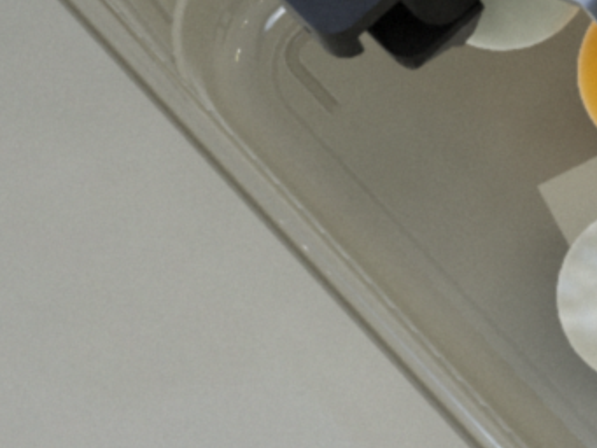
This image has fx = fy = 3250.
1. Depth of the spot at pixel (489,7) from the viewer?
703 mm.
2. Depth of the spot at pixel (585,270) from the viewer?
714 mm.
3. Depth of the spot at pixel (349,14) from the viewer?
619 mm.
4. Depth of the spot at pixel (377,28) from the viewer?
649 mm.
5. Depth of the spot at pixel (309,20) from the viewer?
621 mm.
